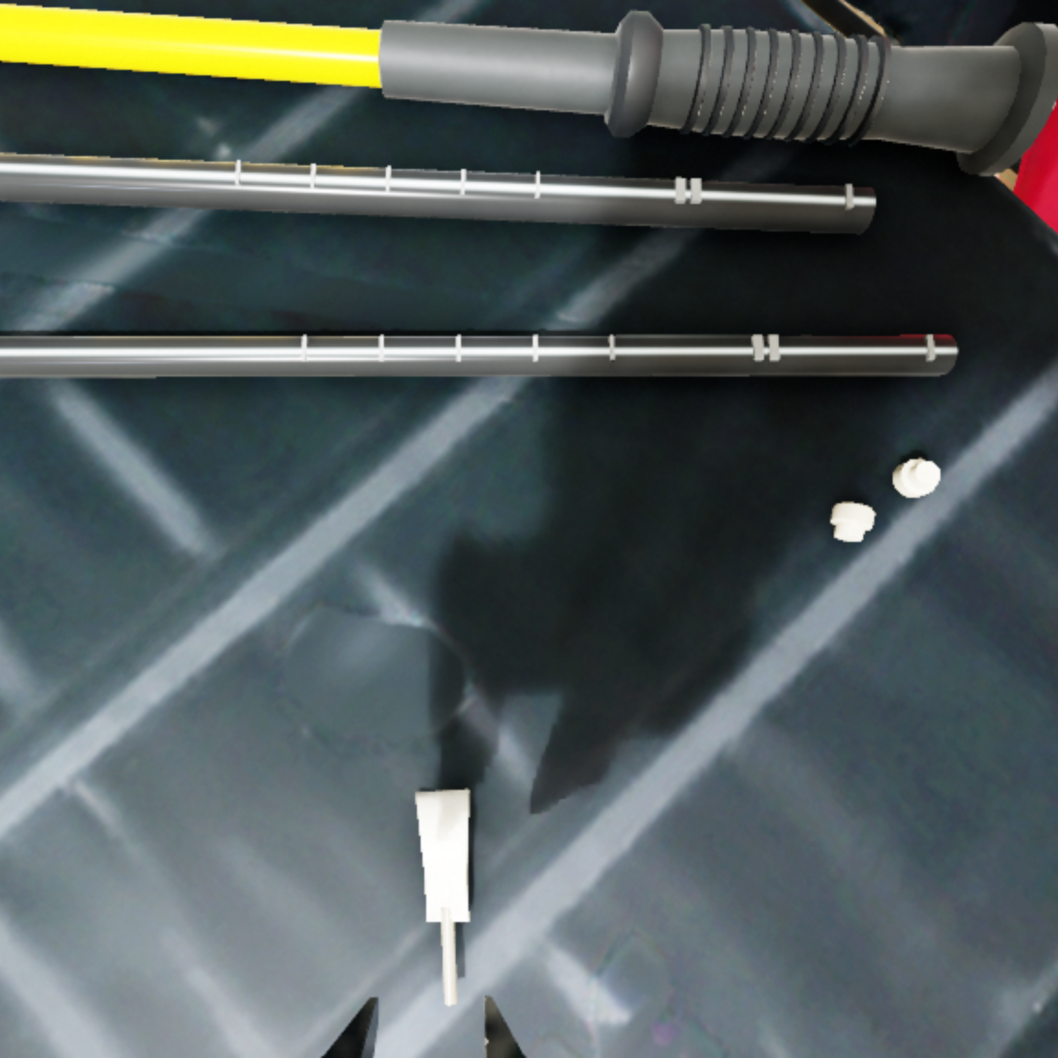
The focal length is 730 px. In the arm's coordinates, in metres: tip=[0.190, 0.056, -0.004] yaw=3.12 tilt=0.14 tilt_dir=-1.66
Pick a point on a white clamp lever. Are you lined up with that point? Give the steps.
White clamp lever: pixel (452, 814)
Where the gripper would land: (438, 918)
Offset right in the picture ≈ 0.004 m
Offset up in the picture ≈ 0.031 m
Picture right, in the arm's axes = (cos(yaw), sin(yaw)) = (cos(3.12), sin(3.12)) = (-1.000, 0.022)
Picture up, in the arm's axes = (-sin(yaw), cos(yaw)) = (-0.022, -1.000)
Move = offset right · picture right + offset up · picture up = 0.004 · (-1.000, 0.022) + 0.031 · (-0.022, -1.000) = (-0.005, -0.031) m
New position = tip + move = (0.190, 0.056) + (-0.005, -0.031) = (0.185, 0.025) m
Length of the move = √((-0.005)² + (-0.031)²) = 0.031 m
Lined up (within 0.02 m)? 0.031 ≥ 0.02, so no
